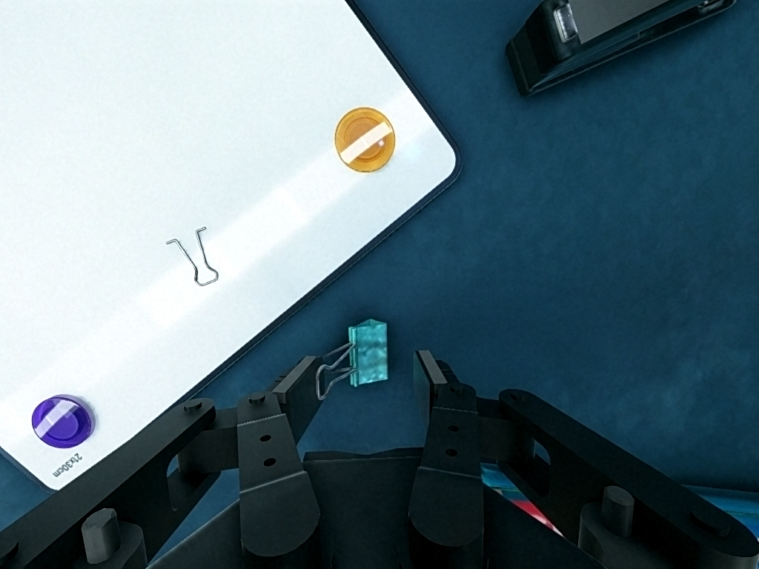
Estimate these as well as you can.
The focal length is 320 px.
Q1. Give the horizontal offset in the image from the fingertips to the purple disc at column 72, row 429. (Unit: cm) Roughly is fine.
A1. 16 centimetres to the left to line up with the purple disc at column 72, row 429.

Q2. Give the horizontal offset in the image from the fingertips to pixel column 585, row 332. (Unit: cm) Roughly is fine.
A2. 13 centimetres to the right to line up with pixel column 585, row 332.

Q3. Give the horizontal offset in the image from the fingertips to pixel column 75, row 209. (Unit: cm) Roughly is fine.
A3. 15 centimetres to the left to line up with pixel column 75, row 209.

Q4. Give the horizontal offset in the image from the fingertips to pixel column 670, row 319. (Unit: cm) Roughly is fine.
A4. 18 centimetres to the right to line up with pixel column 670, row 319.

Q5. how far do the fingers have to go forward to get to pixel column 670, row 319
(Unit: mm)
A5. I'd say 41 millimetres.

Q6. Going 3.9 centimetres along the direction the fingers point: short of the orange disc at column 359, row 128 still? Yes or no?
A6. no

